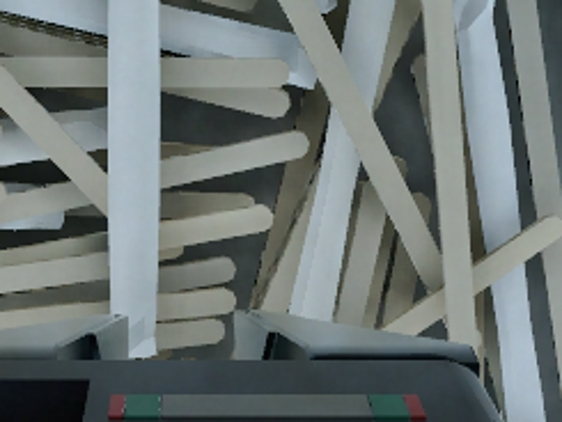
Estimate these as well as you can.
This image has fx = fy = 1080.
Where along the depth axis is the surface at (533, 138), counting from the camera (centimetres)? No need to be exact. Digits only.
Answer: 23
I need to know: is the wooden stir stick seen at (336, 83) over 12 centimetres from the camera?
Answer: Yes
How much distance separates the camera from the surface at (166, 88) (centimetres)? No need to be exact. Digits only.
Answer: 22
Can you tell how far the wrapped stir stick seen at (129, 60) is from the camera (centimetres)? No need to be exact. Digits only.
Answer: 21
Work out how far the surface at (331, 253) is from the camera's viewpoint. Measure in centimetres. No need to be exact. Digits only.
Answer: 23
